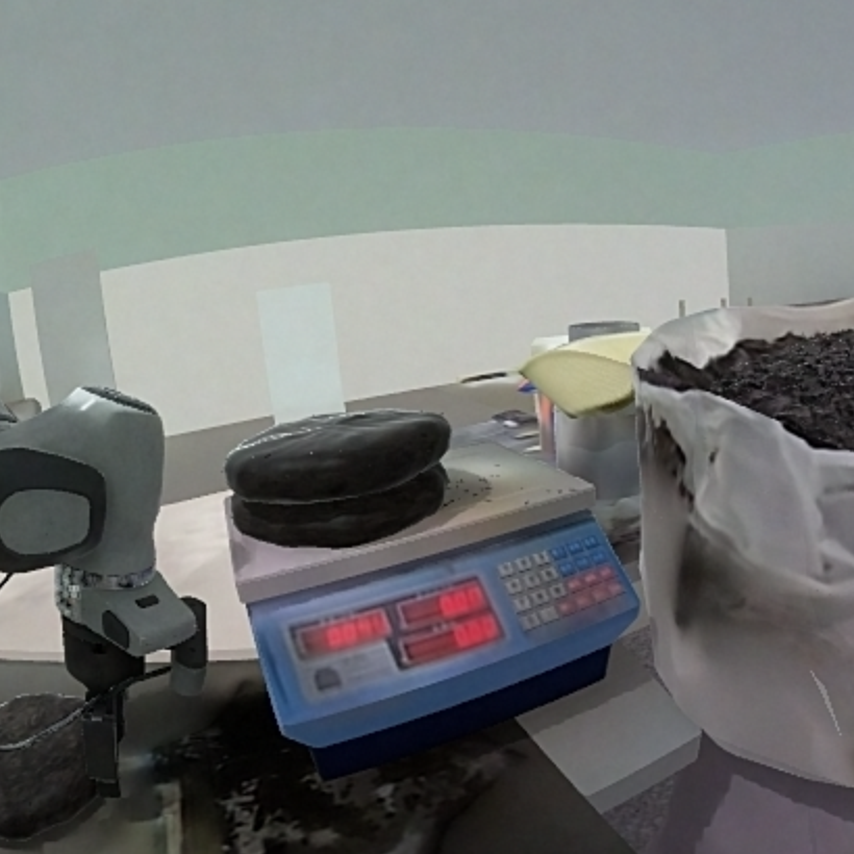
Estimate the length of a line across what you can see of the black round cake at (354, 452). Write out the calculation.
Physical size ≈ 20.1 cm
Edges: (223, 470), (449, 440)
Apparent size = sqrt((449 - 223)^2 + (470 - 440)^2) = 228 px
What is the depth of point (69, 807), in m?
0.357
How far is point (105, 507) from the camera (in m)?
0.357
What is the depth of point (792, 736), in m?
0.391
